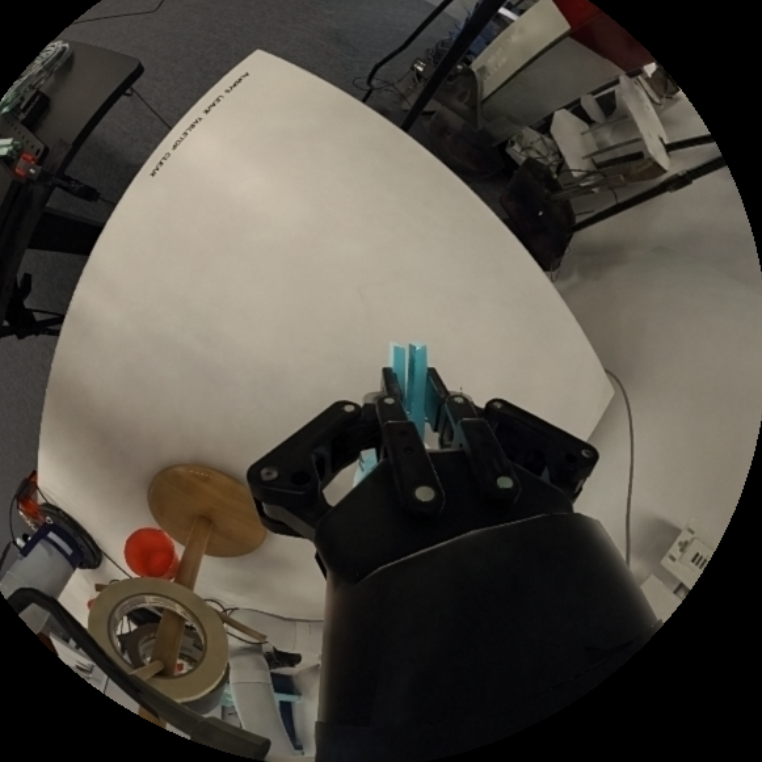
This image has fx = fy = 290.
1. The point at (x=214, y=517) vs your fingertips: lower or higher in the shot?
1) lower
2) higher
1)
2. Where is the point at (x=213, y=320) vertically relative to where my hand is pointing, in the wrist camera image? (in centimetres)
up 1.3 centimetres
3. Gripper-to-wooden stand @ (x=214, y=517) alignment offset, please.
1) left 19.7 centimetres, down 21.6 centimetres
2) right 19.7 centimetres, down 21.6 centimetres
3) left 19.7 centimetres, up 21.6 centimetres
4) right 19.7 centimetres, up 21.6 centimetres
1)
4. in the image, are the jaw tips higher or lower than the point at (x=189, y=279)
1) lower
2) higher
1)
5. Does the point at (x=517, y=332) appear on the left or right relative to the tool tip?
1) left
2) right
2)
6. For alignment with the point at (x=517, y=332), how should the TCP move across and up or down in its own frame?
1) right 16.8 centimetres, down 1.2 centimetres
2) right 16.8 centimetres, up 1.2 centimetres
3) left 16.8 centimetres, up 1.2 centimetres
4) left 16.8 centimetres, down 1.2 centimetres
1)
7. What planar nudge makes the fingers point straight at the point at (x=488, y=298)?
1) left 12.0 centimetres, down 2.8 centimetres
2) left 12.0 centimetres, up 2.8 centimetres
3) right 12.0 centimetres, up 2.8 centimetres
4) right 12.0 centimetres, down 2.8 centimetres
3)
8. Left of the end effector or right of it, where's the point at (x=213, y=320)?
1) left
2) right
1)
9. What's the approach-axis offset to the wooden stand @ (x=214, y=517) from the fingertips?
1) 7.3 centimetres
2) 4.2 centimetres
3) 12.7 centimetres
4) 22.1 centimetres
2)
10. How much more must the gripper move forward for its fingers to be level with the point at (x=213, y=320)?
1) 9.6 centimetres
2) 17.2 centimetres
1)
